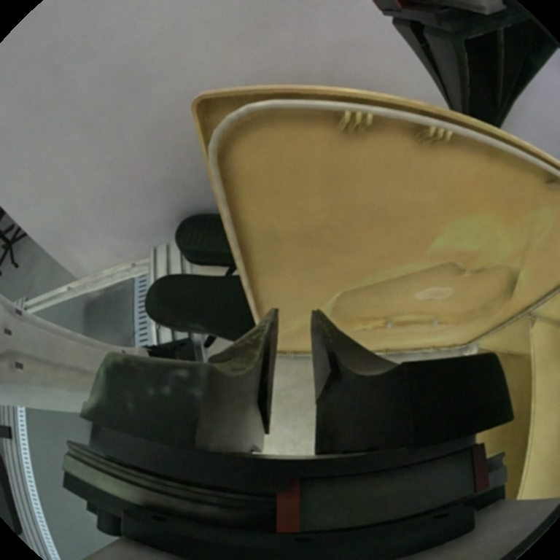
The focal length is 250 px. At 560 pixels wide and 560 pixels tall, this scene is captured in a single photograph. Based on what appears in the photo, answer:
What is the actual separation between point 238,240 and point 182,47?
11.15 inches

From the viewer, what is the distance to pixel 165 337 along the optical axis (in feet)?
1.28

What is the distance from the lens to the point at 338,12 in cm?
19.0

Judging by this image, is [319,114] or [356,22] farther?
[356,22]

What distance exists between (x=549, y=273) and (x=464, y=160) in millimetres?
200

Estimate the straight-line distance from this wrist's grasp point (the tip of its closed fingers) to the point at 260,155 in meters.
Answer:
0.08

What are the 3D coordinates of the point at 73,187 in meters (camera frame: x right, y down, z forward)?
(-0.339, -0.152, 0.297)

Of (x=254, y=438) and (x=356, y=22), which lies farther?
(x=356, y=22)

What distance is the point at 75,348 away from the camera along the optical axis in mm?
121

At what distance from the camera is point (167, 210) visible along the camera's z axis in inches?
16.56

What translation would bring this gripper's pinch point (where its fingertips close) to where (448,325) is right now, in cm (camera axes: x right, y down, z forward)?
(20.5, 4.3, 12.5)

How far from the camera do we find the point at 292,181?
0.10m

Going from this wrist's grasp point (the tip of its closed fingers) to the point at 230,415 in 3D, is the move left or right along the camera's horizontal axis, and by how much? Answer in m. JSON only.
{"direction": "left", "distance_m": 0.018}

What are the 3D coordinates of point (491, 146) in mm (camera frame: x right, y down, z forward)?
(88, -55, 68)

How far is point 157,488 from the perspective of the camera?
2.6 centimetres

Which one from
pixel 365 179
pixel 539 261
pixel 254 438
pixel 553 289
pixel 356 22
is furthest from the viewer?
pixel 356 22

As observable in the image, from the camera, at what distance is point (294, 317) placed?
0.795 ft

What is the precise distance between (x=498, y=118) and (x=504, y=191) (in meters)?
0.04

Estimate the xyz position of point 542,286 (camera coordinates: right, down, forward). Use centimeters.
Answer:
(28.4, 0.7, 16.7)

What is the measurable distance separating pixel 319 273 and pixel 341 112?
0.361 feet

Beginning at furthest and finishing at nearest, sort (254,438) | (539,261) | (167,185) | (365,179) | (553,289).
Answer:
(167,185), (553,289), (539,261), (365,179), (254,438)

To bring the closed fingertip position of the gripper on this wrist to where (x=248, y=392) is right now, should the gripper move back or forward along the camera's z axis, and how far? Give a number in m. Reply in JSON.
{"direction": "back", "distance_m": 0.078}

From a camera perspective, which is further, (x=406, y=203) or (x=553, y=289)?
(x=553, y=289)

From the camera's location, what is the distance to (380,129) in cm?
7.4

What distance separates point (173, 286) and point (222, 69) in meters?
0.32

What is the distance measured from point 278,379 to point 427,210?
0.32 meters

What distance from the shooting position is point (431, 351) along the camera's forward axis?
34.7 centimetres
